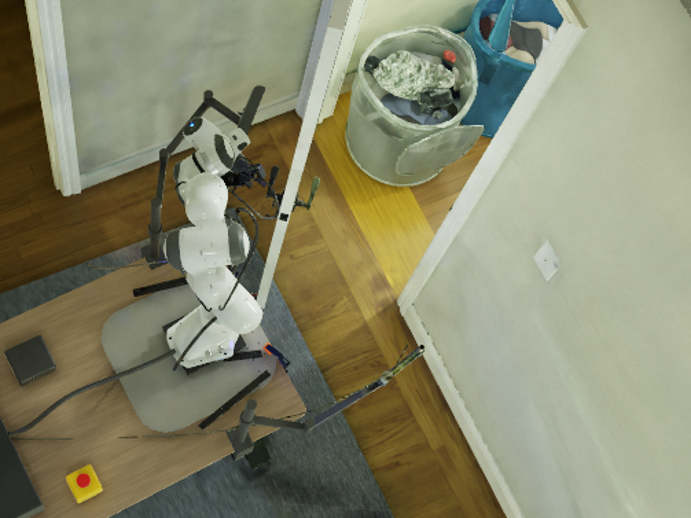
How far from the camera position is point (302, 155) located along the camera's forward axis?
343.3cm

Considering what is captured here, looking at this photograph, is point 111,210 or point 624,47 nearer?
point 624,47

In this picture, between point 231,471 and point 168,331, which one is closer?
point 168,331

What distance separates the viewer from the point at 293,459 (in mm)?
4502

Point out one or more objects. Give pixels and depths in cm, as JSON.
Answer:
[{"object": "emergency stop box", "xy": [83, 478], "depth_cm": 353.4}, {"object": "small computer", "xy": [30, 368], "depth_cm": 365.9}, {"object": "hamper", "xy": [390, 136], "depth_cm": 465.9}, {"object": "mottled cloth", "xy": [400, 81], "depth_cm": 465.5}, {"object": "door", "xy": [291, 194], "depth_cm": 368.2}]

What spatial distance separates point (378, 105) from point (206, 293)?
1.56m

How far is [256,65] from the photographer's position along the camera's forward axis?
14.732 ft

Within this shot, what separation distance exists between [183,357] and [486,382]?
3.782 ft

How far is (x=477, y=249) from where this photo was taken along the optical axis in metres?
3.89

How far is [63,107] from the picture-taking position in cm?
407.7

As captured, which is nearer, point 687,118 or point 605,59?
point 687,118

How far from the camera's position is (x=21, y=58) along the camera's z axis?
491.0 centimetres

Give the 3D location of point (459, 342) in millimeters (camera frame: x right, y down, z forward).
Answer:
(400, 294, 4351)

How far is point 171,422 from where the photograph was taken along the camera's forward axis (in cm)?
371.6

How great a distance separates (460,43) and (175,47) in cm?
118.2

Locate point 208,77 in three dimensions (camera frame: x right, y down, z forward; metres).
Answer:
(-0.490, -0.647, 4.399)

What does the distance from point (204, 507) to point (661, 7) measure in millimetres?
2586

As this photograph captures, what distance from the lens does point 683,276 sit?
2.86m
